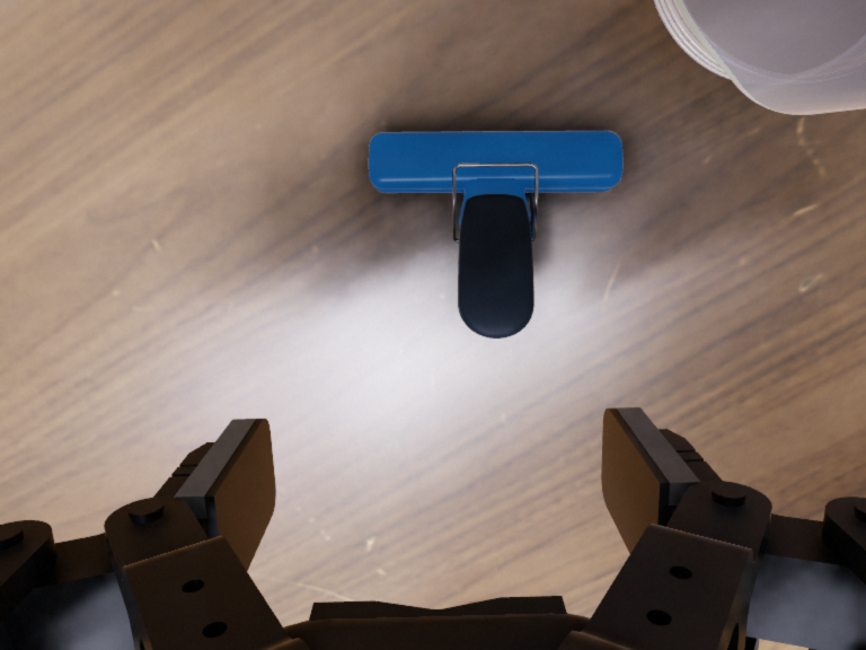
From the wrist cam's point of view, where is the point at (663, 51) relative to the gripper's aim, horizontally and vertically?
Right by 69 mm, up by 93 mm.
How far is the point at (87, 403) laterally from where the fingertips are?
Left by 123 mm.
how much to move the arm left or right and up or down so it lines up with the point at (429, 572)
Left by 3 mm, down by 88 mm.
Give the along-axis distance from the fingertip plane to the point at (87, 403).
91 mm.
How far should the end effector advance along its axis to be level with the point at (663, 51)?
86 mm.
Along the tool's pointing axis, how far past the tip is the point at (429, 572)?
87 mm.
